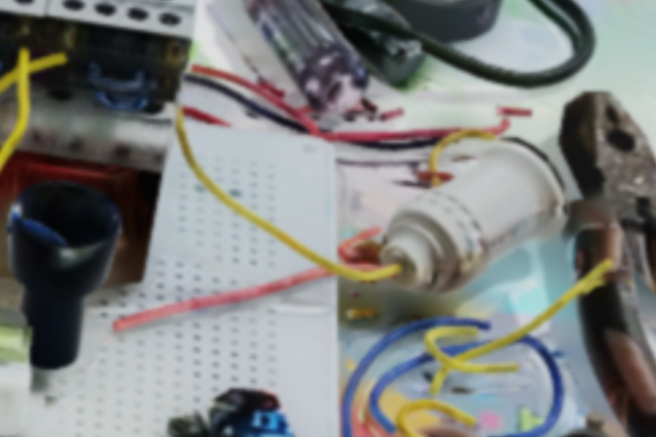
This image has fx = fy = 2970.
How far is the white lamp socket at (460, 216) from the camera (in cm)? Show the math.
Actual span ≈ 3.1 cm
Edge pixels: (440, 186), (493, 263)
Apparent span = √((493 - 440)² + (263 - 186)²) = 93 px
Distance = focal length · actual span / apparent span = 2970 · 3.1 / 93 = 99.0 cm
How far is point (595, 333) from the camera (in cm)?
95.2
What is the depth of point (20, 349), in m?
0.871
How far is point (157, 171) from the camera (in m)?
0.915
